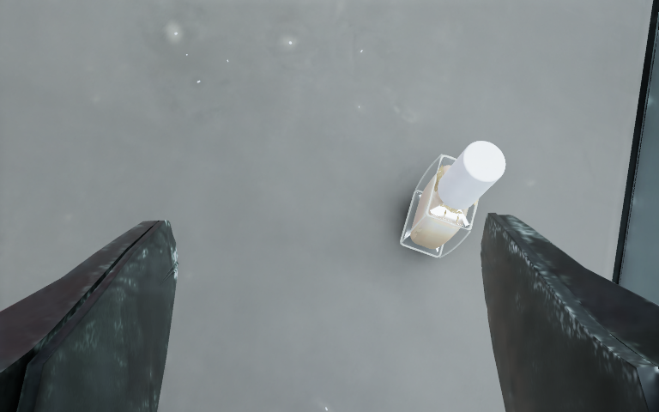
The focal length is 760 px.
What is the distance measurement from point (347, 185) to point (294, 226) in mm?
29

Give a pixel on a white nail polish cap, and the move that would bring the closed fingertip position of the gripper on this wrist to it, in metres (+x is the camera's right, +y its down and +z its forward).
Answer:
(471, 178), offset (0.048, -0.010, 0.110)

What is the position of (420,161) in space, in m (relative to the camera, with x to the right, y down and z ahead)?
(0.039, -0.019, 0.324)

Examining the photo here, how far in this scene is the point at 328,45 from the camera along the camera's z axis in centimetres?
33.5

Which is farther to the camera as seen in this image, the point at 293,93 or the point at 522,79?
the point at 522,79

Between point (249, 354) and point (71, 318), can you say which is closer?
point (71, 318)

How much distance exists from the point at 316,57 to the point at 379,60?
2.9 cm

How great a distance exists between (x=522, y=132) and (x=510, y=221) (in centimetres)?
21.0

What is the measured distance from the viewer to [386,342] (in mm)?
294

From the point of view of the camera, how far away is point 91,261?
0.119 metres

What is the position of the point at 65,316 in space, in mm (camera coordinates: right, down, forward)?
(-33, 14, 96)

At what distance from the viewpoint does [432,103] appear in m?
0.334

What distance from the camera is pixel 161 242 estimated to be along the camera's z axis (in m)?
0.141

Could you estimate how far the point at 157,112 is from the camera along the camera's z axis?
0.310 metres

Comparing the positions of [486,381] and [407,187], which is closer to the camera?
[486,381]

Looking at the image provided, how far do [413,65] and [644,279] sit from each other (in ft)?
0.444

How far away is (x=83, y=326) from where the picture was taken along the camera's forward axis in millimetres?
97

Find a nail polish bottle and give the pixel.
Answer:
[427, 225]

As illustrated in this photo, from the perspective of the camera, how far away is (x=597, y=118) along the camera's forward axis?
0.347 metres
